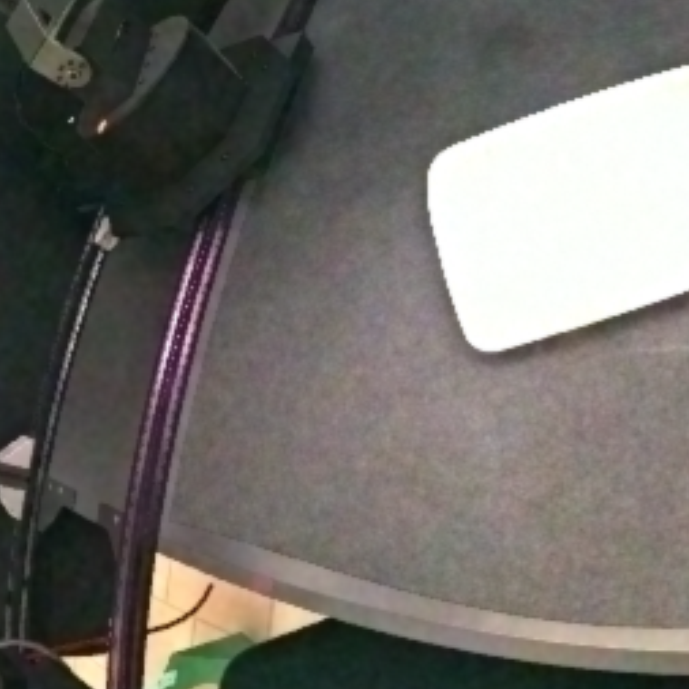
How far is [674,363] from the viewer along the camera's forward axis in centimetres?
22.6

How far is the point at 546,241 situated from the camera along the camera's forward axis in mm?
277

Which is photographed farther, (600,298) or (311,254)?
(311,254)

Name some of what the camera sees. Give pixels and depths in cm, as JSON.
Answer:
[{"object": "plate", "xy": [497, 205], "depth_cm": 30.0}]

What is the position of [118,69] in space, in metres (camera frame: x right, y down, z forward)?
(-0.170, -0.189, 0.331)

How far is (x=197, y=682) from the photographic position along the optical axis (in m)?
0.88

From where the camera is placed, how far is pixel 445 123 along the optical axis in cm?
34.3

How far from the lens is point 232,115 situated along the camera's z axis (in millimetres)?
389

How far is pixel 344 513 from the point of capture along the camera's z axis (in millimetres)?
291

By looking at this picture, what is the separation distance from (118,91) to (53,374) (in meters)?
0.26

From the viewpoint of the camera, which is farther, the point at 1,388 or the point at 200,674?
the point at 200,674

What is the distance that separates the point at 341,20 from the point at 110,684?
58.7 cm

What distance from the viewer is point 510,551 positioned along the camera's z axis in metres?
0.24

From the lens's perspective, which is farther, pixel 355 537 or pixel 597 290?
pixel 355 537

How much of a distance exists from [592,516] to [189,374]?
283mm

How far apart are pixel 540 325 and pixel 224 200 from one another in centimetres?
26.6

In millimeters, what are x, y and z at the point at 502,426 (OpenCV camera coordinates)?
(78, 42, 262)

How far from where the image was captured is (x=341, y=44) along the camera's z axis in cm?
43.3
